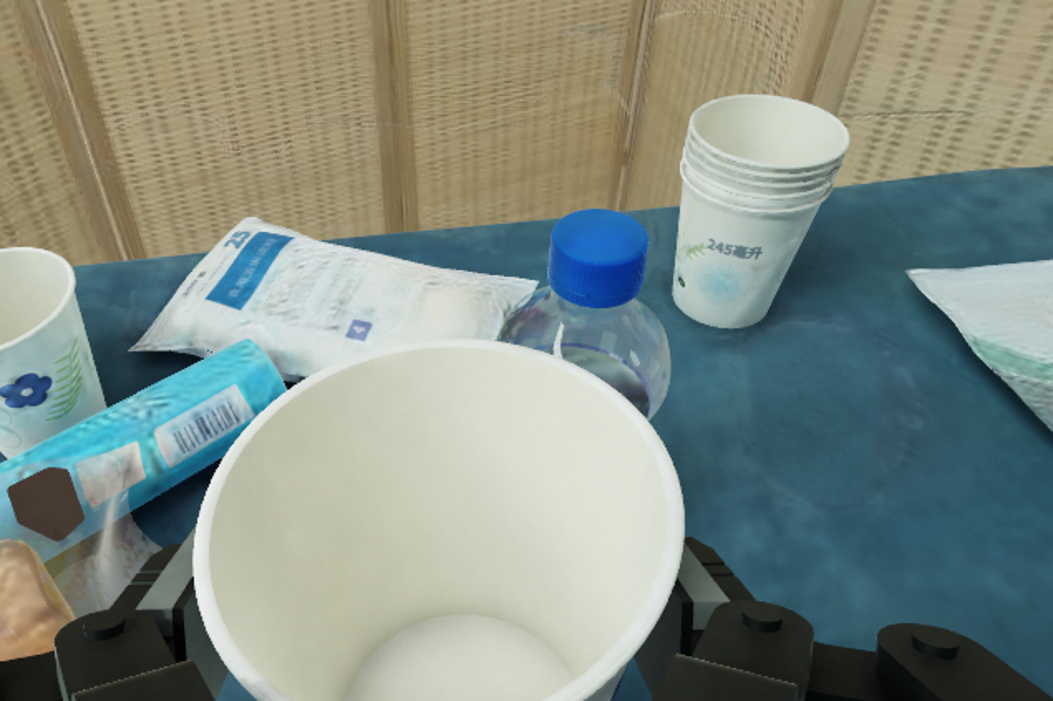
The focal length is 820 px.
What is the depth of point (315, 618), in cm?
16.4
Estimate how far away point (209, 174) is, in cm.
131.9
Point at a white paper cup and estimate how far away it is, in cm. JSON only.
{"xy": [485, 481], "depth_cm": 16.7}
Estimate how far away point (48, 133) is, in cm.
114.8
